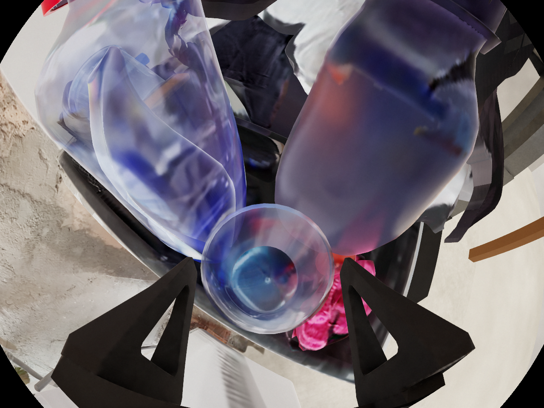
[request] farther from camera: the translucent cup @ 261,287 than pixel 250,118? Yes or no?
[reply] no
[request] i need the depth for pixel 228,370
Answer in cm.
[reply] Looks like 57.1cm.
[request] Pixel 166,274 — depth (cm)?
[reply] 8.2cm.
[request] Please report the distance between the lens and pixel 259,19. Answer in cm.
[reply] Approximately 13.8cm.
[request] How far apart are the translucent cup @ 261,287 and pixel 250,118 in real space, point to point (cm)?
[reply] Approximately 24.2cm.
